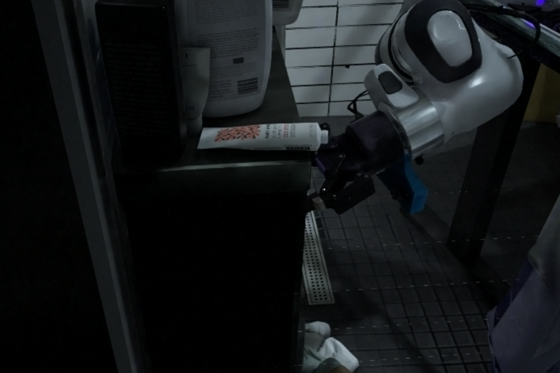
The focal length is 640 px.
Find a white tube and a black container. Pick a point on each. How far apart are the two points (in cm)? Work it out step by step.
White tube: at (289, 136), depth ~ 66.0 cm
Black container: at (155, 81), depth ~ 61.1 cm
Offset across the image ~ 14.0 cm
Depth offset = 66.0 - 61.1 = 4.9 cm
Total distance = sqrt(offset across the image**2 + depth offset**2) = sqrt(14.0**2 + 4.9**2) = 14.8 cm
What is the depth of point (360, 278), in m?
1.814
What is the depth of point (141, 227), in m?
0.719
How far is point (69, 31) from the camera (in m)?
0.561
